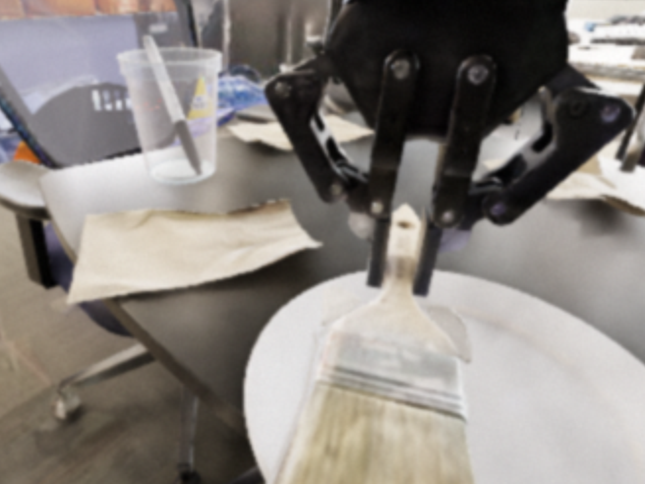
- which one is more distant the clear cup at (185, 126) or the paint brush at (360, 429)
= clear cup
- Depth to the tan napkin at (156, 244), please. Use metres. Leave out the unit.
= 0.311
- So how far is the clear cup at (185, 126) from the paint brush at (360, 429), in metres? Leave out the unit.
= 0.321
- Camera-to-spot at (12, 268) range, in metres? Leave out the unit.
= 1.435
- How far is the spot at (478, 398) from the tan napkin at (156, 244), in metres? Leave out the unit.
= 0.225
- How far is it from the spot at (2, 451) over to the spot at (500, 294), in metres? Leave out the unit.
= 1.089
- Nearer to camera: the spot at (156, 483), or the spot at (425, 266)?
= spot at (425, 266)
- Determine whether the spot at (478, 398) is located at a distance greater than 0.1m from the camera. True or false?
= True
